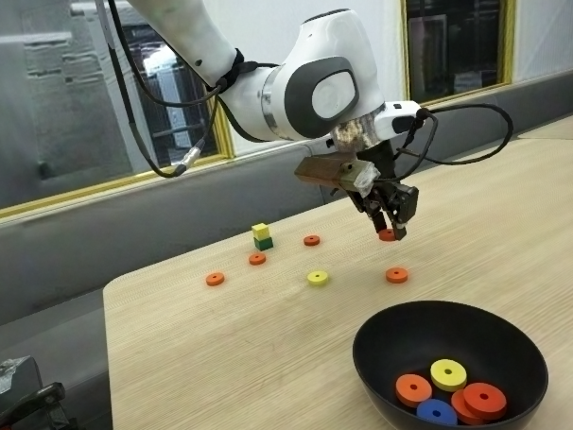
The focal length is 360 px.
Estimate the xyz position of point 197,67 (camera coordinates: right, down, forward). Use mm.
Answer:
(-112, -185, 454)

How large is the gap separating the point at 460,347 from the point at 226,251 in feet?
1.783

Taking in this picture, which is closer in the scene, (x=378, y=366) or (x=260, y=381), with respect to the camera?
(x=378, y=366)

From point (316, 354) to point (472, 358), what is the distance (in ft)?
0.602

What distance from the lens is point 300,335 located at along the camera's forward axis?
512mm

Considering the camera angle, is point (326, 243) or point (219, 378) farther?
point (326, 243)

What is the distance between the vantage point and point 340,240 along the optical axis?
78.9 cm

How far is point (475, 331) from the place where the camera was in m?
0.407

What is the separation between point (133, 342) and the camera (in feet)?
1.848

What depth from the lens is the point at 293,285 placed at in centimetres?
64.4

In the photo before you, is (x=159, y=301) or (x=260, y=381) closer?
(x=260, y=381)

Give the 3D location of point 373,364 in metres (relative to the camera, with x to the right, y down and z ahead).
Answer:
(0.099, 0.169, 0.407)

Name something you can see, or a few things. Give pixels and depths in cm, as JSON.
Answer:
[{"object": "orange disc", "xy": [415, 386], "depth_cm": 38.4}, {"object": "yellow disc", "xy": [454, 376], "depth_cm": 38.6}]

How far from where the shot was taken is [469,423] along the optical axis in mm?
342

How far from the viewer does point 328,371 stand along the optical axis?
440 millimetres

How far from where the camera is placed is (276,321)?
55.3cm

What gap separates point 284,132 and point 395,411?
320 millimetres

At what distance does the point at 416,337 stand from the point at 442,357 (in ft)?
0.114
